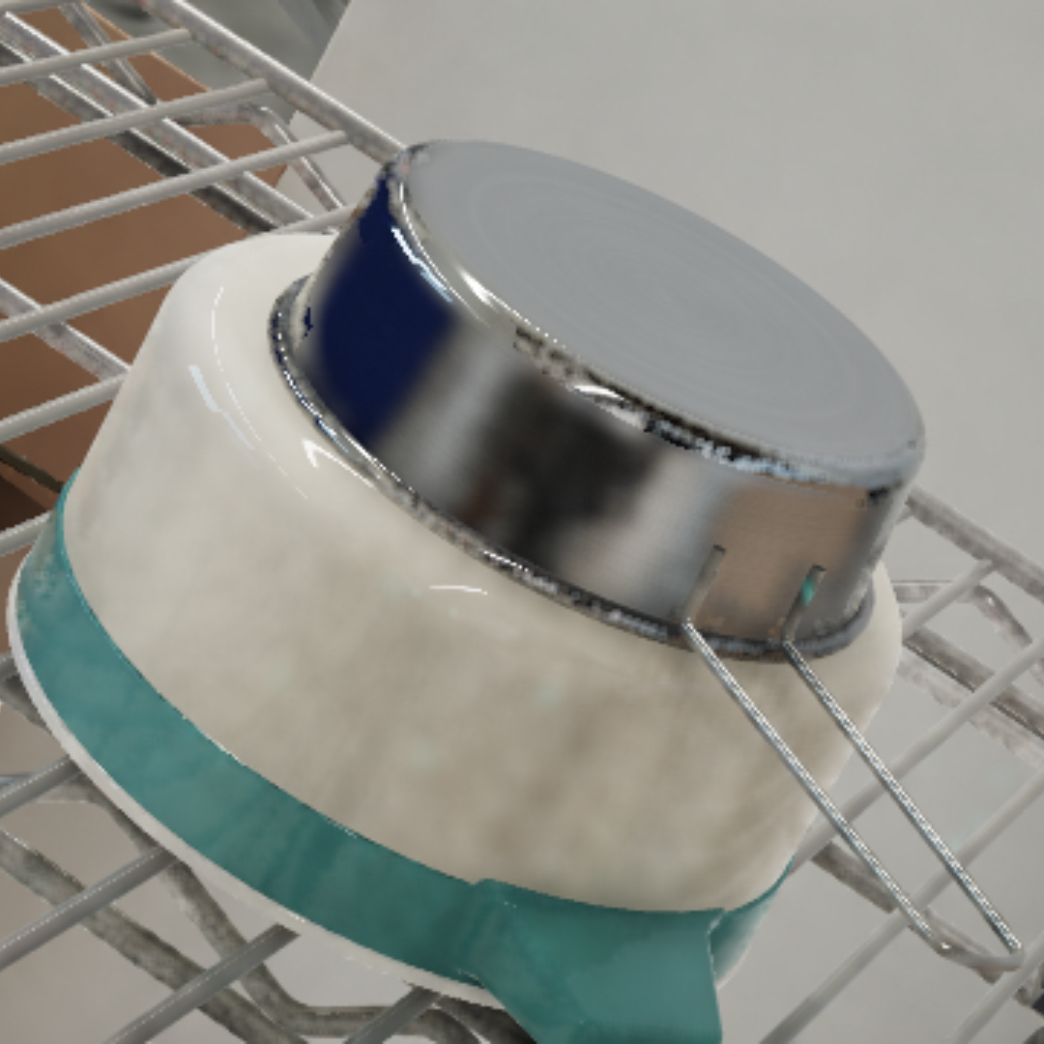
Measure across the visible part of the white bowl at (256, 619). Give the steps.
Actual size ≈ 6.3 cm
Edge pixels: (200, 875), (530, 590)
Apparent size = √((530 − 200)² + (875 − 590)²) = 436 px
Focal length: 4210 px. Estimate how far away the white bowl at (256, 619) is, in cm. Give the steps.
Distance from the camera = focal length × actual size / apparent size = 4210 × 6.3 / 436 = 60.8 cm
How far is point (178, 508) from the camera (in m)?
0.584
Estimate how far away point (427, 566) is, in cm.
56.6
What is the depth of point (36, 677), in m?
0.603
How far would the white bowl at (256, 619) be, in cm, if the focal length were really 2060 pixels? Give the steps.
Distance from the camera = focal length × actual size / apparent size = 2060 × 6.3 / 436 = 29.8 cm
